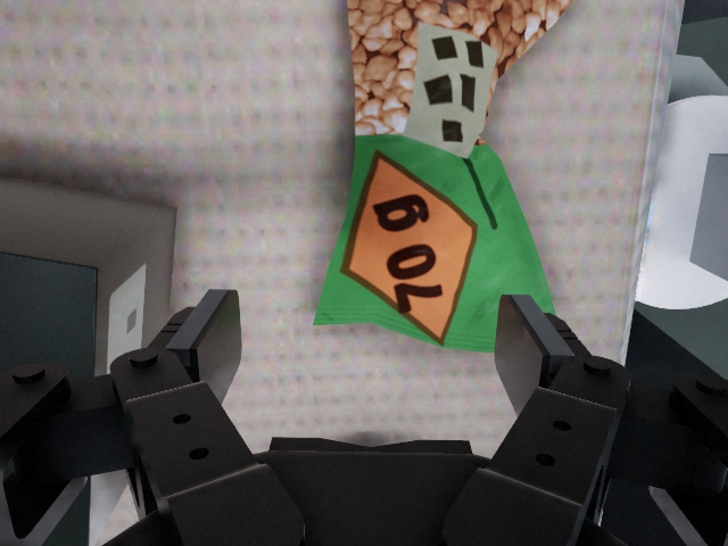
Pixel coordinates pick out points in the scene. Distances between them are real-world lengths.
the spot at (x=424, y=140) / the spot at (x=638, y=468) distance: 13.6 centimetres
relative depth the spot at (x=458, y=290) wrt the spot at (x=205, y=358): 10.0 centimetres
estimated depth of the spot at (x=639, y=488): 49.1 centimetres
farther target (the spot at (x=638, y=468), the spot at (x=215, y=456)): The spot at (x=638, y=468)
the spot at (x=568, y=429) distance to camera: 8.2 centimetres
